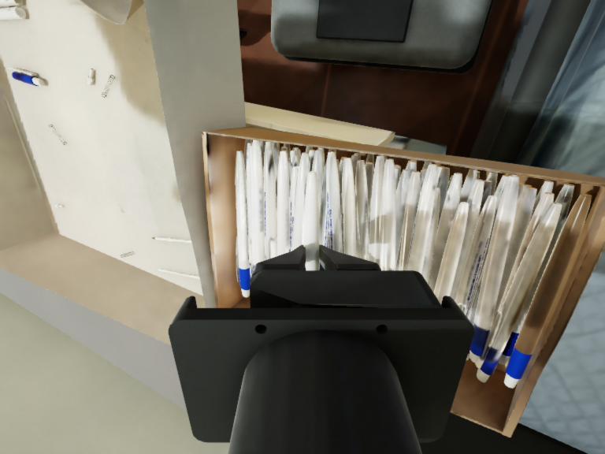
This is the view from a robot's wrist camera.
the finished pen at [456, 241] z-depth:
0.184 meters
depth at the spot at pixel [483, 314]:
0.196 meters
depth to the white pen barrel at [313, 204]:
0.172 meters
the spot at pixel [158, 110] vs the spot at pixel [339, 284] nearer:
the spot at pixel [339, 284]
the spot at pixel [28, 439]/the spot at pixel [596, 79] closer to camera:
the spot at pixel [596, 79]
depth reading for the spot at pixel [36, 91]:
0.366 meters
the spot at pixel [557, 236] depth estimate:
0.180 meters
